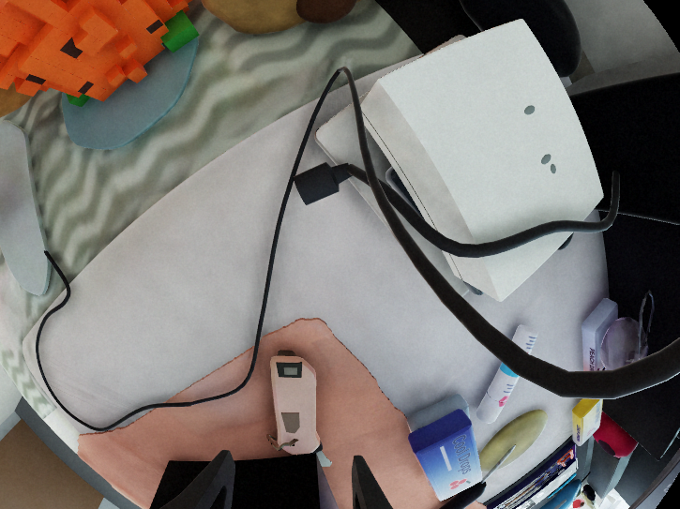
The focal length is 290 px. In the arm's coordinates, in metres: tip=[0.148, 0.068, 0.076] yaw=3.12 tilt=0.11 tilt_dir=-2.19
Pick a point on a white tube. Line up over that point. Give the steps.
White tube: pixel (500, 396)
Spot straight below the gripper: (292, 402)
Gap right in the image ≈ 0.130 m
Gap up in the image ≈ -0.015 m (measured in the arm's xy plane; from this camera angle, the point appears above the landing spot)
Image right, in the arm's axes = (cos(yaw), sin(yaw)) = (cos(3.12), sin(3.12)) = (-1.000, 0.022)
Image up, in the arm's axes = (-sin(yaw), cos(yaw)) = (-0.022, -1.000)
Move = gap right · image right + gap up · image up = 0.130 · (-1.000, 0.022) + (-0.015) · (-0.022, -1.000) = (-0.130, 0.018) m
Goal = tip + move = (0.148, 0.068) + (-0.130, 0.018) = (0.018, 0.086) m
Distance to move = √((-0.130)² + 0.018²) = 0.131 m
Lined up before the move (within 0.02 m)? 0.131 ≥ 0.02, so no
